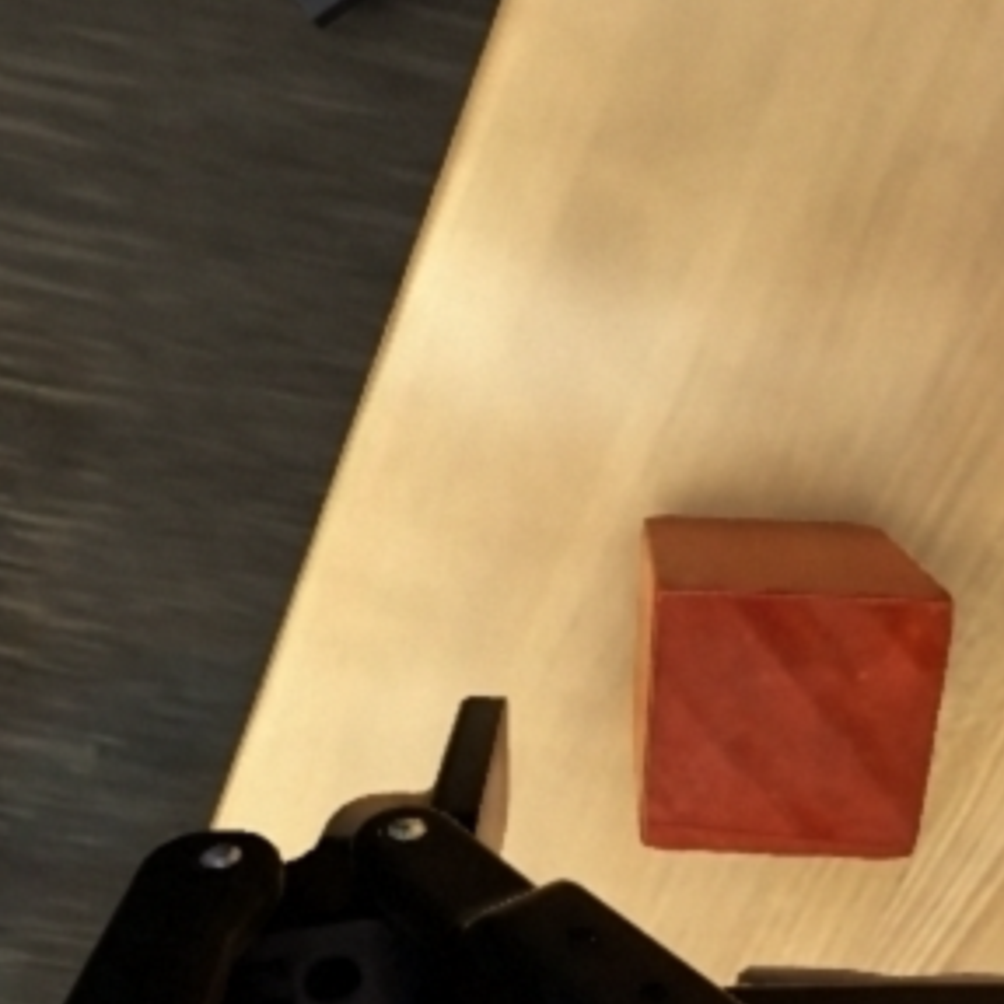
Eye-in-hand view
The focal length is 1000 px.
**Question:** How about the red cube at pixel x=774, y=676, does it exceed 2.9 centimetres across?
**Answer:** yes

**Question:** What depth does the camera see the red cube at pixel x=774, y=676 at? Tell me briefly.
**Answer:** I'd say 16.6 centimetres.

